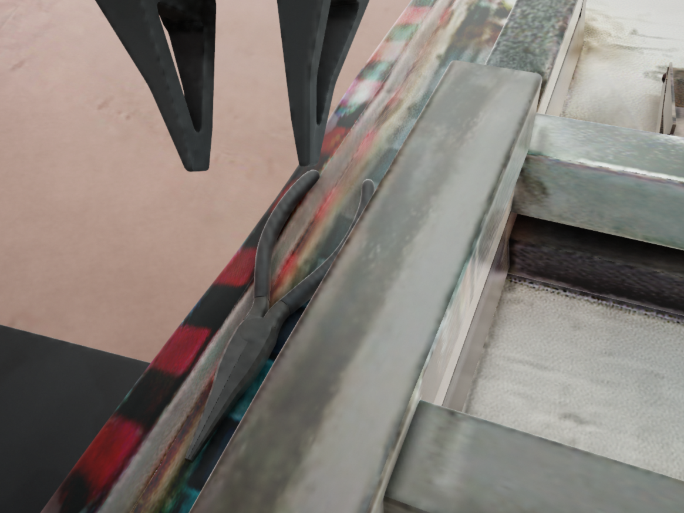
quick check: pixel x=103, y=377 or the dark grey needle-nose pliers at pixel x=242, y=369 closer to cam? dark grey needle-nose pliers at pixel x=242, y=369
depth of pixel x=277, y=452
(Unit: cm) 11.6
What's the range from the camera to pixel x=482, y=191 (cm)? 16.0
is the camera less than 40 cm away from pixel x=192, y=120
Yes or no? Yes
